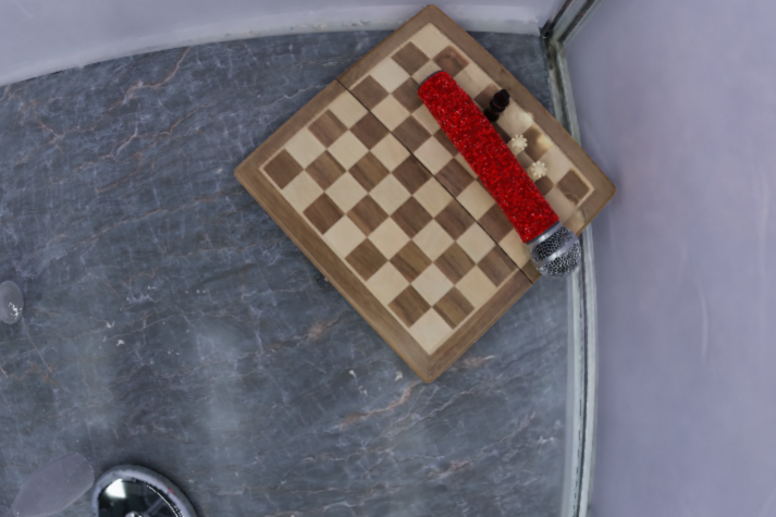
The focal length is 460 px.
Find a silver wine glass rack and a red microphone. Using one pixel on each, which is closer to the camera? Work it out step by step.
Silver wine glass rack: at (120, 512), depth ≈ 42.9 cm
Red microphone: at (564, 249), depth ≈ 38.9 cm
Depths: 38.9 < 42.9
Answer: red microphone
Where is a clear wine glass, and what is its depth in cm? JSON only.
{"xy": [36, 500], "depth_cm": 32.3}
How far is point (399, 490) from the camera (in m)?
0.449
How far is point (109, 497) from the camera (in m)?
0.430
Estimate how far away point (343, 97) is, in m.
0.454
